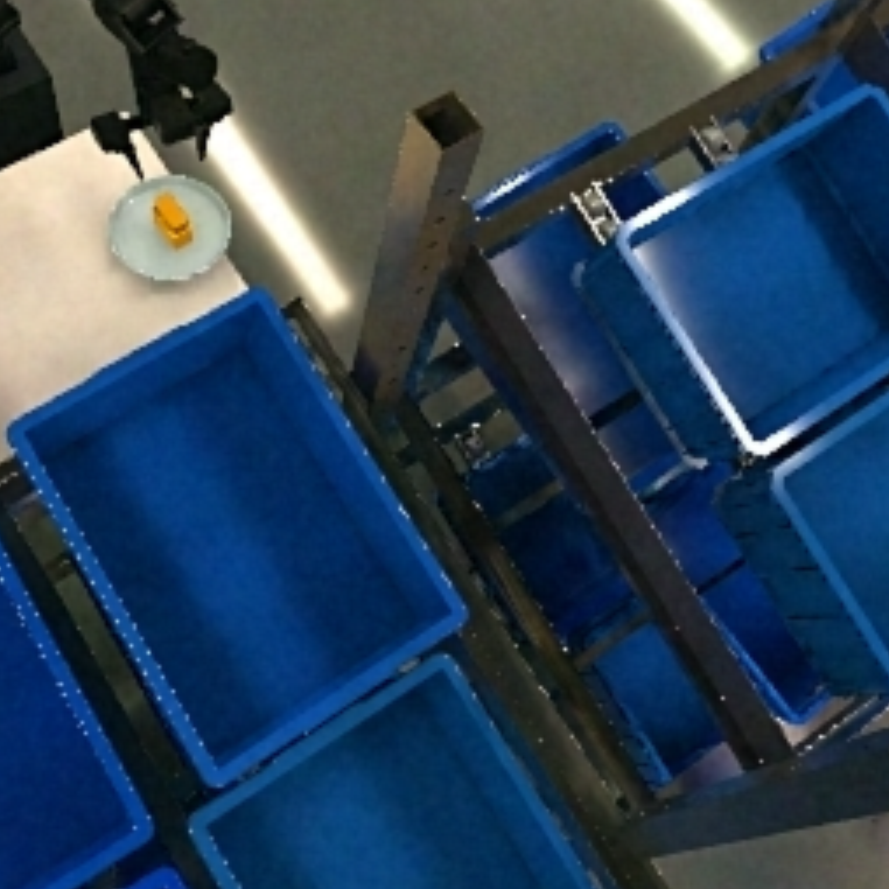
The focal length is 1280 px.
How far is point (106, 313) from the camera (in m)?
1.878
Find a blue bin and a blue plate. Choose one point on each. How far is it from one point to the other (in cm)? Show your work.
Blue bin: at (267, 467), depth: about 168.0 cm
Blue plate: at (131, 218), depth: about 194.0 cm
Difference across the image: about 41.7 cm
Depth difference = 194.0 - 168.0 = 26.0 cm
Total distance = sqrt(difference across the image^2 + depth difference^2) = sqrt(41.7^2 + 26.0^2) = 49.1 cm
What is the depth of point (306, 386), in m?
1.564
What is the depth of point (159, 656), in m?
1.592
